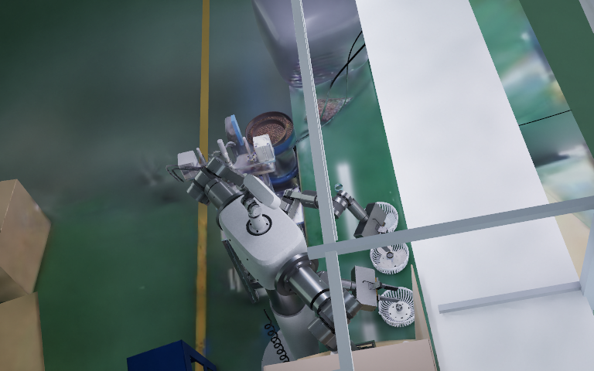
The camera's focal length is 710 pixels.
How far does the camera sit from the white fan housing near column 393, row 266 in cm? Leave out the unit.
294
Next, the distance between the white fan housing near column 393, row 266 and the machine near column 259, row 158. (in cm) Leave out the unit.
73
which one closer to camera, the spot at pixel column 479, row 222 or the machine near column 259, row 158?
spot at pixel column 479, row 222
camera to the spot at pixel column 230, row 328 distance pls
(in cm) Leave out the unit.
380
